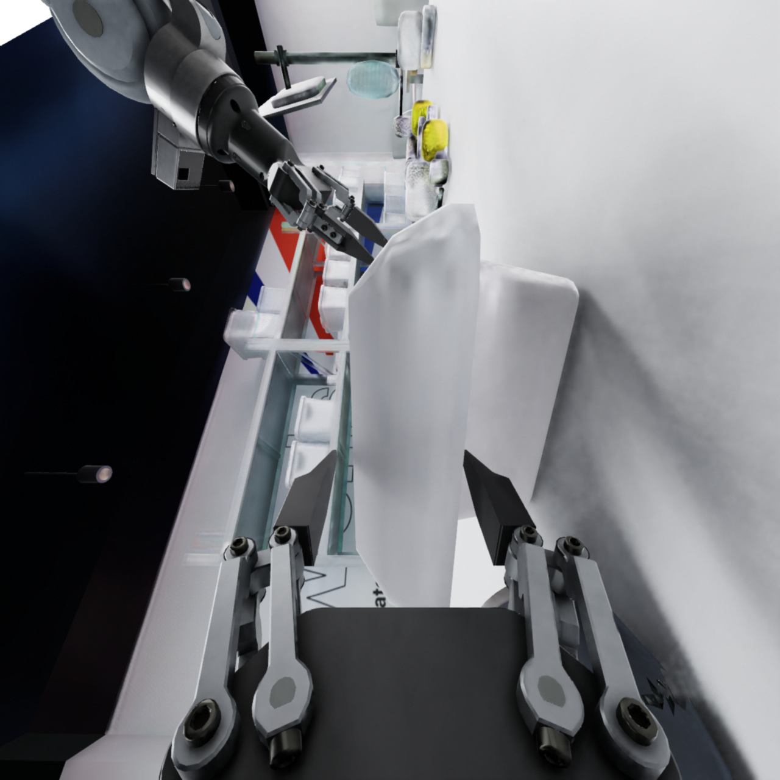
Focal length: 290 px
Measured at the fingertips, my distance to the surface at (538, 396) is 10 cm.
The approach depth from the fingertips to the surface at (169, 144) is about 22 cm.
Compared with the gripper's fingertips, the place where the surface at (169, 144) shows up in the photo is higher.
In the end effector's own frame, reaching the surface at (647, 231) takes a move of 11 cm right, 11 cm up and 1 cm forward.
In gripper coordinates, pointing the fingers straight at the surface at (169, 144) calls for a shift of 22 cm left and 22 cm up.
